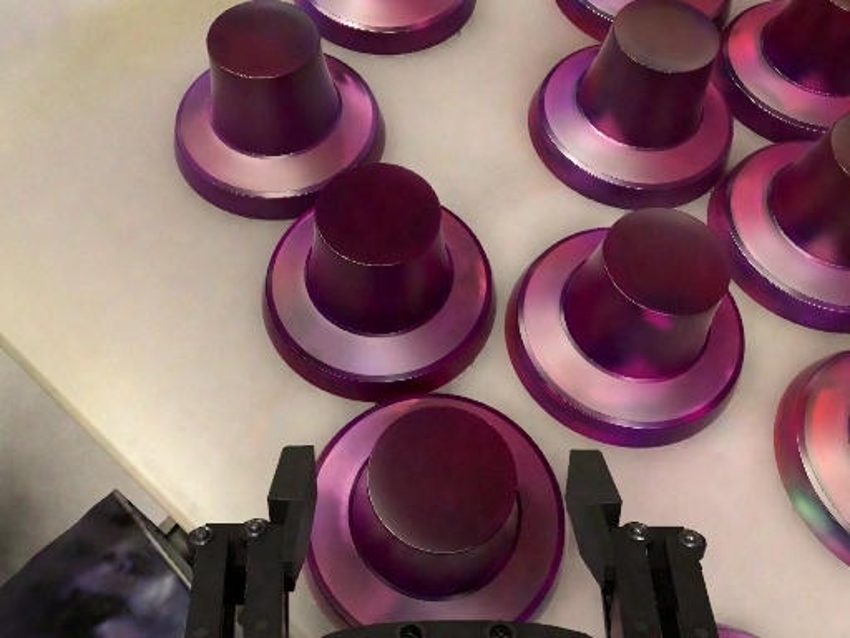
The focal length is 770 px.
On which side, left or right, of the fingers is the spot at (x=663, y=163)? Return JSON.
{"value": "right"}
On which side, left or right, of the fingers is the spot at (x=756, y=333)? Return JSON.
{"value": "right"}
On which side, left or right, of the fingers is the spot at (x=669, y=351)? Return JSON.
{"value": "right"}
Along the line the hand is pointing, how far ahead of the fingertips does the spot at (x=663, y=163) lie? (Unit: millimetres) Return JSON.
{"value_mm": 121}
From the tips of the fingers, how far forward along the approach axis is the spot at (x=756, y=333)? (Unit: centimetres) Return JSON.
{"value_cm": 8.0}
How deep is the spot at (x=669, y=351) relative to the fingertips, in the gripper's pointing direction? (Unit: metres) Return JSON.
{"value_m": 0.046}
